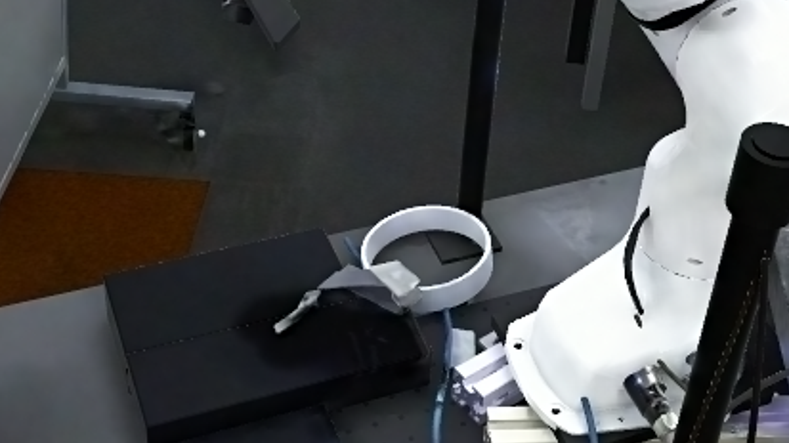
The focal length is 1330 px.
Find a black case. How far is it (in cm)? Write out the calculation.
Position in the image: (283, 358)
Endpoints: (133, 402), (417, 322)
Apparent size = √((417 - 133)² + (402 - 322)²) = 295 px
Actual size ≈ 26.4 cm
Depth = focal length · actual size / apparent size = 1330 · 26.4 / 295 = 119.0 cm
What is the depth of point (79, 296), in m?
1.318
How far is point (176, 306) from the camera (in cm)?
124.0
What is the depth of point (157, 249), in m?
2.520
